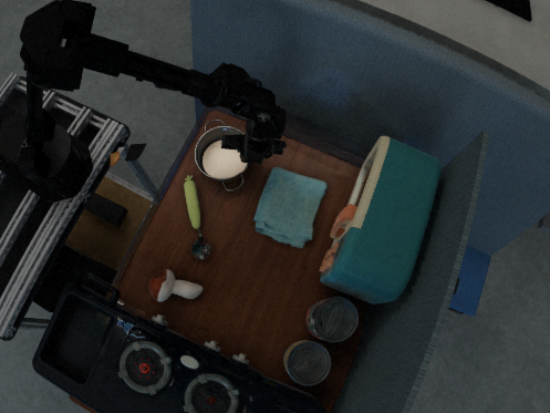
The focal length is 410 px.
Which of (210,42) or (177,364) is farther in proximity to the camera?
(210,42)

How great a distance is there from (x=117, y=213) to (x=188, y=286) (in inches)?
25.54

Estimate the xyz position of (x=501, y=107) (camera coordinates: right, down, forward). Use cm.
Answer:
(36.2, -15.1, 56.5)

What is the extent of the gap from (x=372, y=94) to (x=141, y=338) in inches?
21.28

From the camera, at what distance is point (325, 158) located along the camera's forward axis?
721 mm

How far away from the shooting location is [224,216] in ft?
2.24

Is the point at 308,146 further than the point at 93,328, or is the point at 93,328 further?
the point at 308,146

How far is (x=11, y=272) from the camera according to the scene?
662mm

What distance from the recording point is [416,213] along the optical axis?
0.53 m

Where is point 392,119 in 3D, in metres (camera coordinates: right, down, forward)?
(0.208, -0.152, 0.687)

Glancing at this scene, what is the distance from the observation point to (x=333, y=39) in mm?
594

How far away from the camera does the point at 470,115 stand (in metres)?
0.61

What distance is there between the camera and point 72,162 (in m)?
0.62

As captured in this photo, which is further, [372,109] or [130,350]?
[372,109]

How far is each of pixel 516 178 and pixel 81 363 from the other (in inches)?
32.67

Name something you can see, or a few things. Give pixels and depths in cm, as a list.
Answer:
- light blue napkin (283, 217): 67.6 cm

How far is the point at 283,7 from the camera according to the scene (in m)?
0.57

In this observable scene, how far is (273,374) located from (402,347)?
234mm
